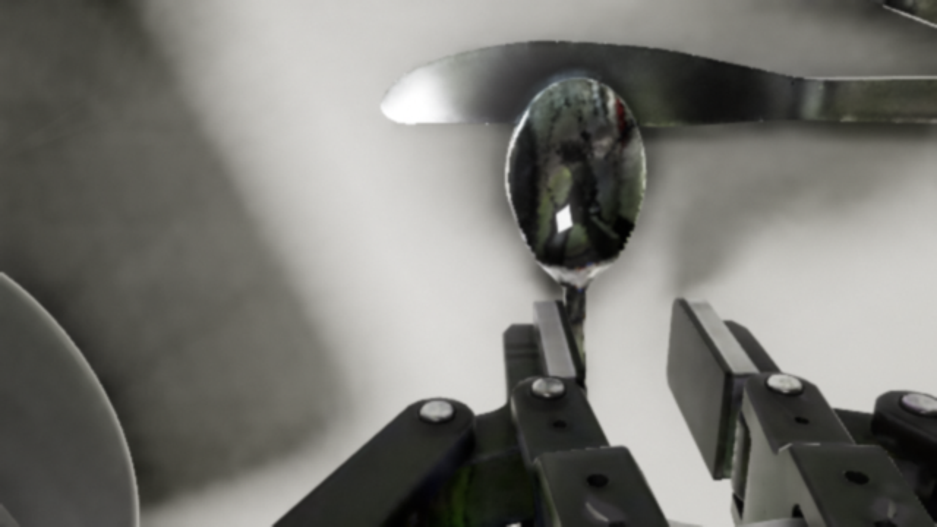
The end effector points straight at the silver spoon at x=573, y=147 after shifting 1.0 cm to the left and 4.3 cm up.
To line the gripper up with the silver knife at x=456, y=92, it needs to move 3.6 cm to the left.
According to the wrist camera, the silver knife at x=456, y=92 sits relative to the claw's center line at 5.3 cm up.
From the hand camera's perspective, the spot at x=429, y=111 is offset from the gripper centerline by 4.9 cm up.
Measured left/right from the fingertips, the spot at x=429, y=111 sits 4.2 cm to the left.
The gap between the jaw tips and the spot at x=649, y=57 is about 6.4 cm.
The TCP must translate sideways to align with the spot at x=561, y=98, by 1.2 cm to the left.
